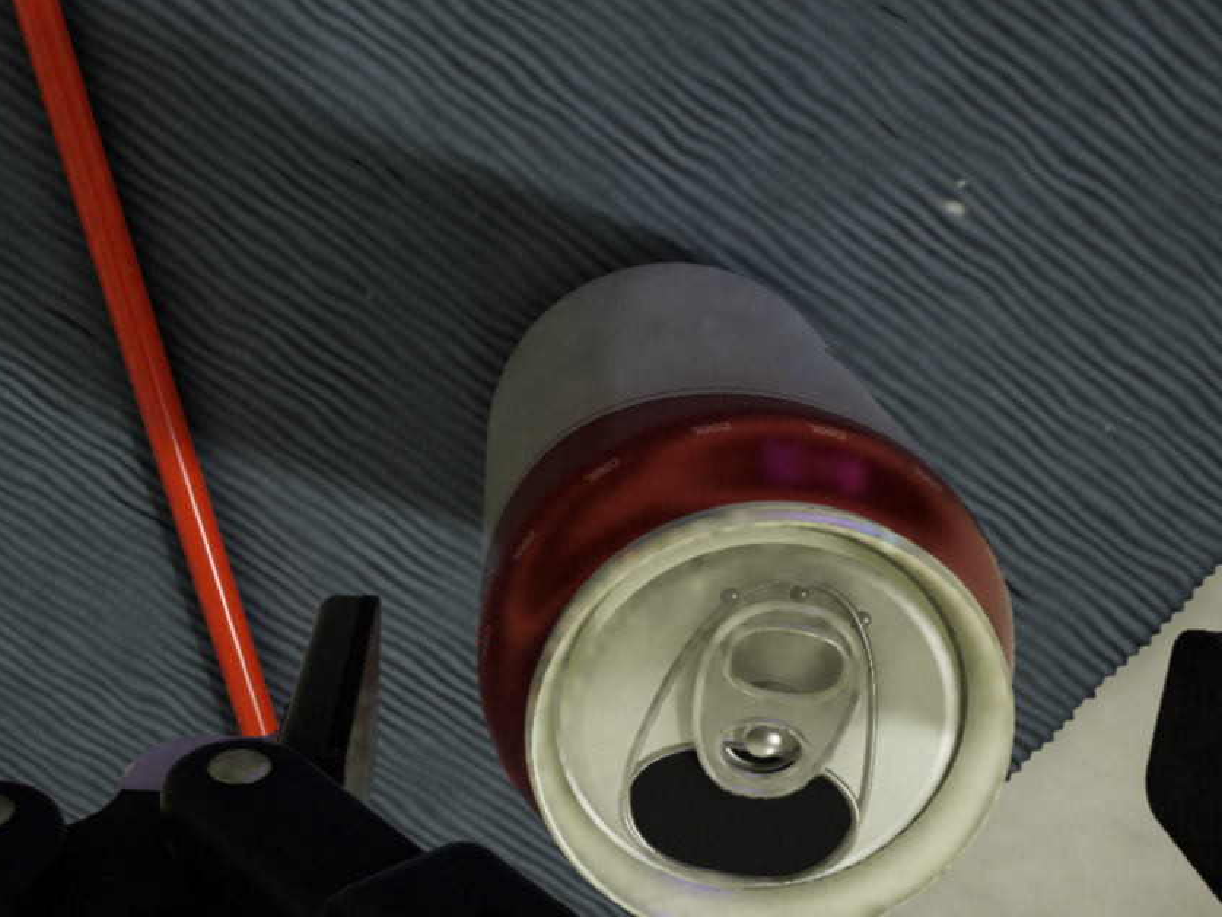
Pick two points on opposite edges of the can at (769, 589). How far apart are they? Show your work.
Real span ≈ 5.9 cm
Edge pixels: (480, 589), (1007, 589)
Span in the image = 1007 - 480 = 527 px
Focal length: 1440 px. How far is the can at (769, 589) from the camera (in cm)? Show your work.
Depth = focal length * real span / span in the image = 1440 * 5.9 / 527 = 16.1 cm
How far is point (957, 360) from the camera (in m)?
0.265
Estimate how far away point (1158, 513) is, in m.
0.273
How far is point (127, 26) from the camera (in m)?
0.250
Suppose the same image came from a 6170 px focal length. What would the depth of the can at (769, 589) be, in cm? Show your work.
Depth = focal length * real span / span in the image = 6170 * 5.9 / 527 = 69.1 cm
